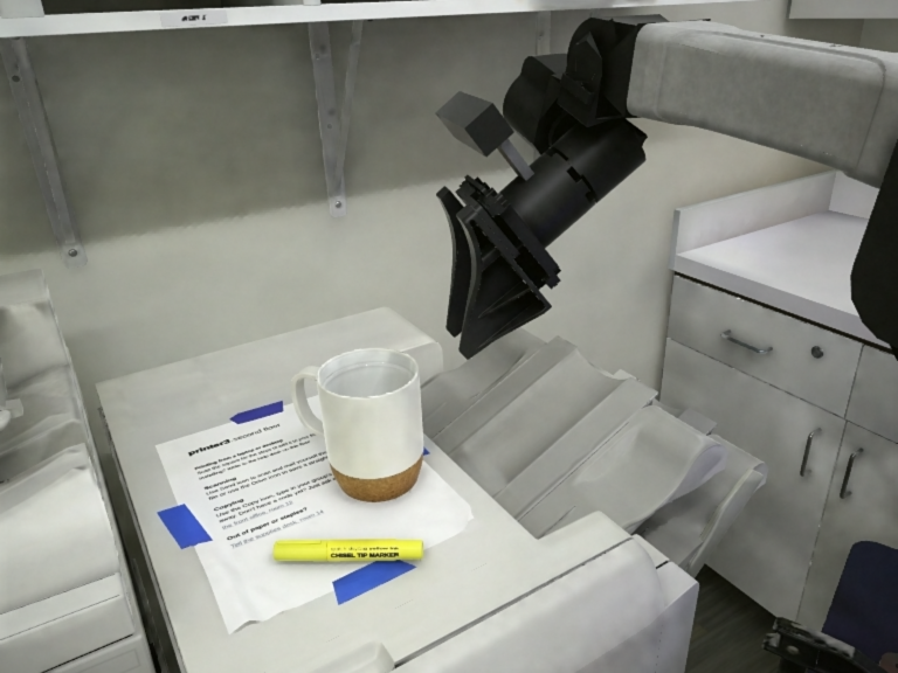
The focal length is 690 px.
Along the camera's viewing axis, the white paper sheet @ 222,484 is 64.6 cm out.
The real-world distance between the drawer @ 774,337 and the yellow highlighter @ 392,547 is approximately 112.6 cm.
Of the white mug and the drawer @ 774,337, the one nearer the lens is the white mug.
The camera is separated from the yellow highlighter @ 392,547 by 54.4 cm.
